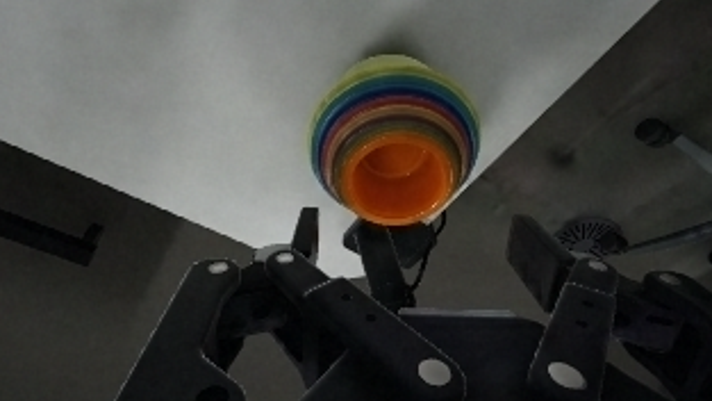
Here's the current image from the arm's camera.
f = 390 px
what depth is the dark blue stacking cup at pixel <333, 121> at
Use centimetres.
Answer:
17.2
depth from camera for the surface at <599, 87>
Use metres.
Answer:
0.859
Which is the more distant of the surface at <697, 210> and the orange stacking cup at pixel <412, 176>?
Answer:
surface at <697, 210>
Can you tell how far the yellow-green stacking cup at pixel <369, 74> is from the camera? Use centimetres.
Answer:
16.8
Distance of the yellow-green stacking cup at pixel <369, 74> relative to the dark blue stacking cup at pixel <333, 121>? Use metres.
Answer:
0.026
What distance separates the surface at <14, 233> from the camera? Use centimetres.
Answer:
98.3
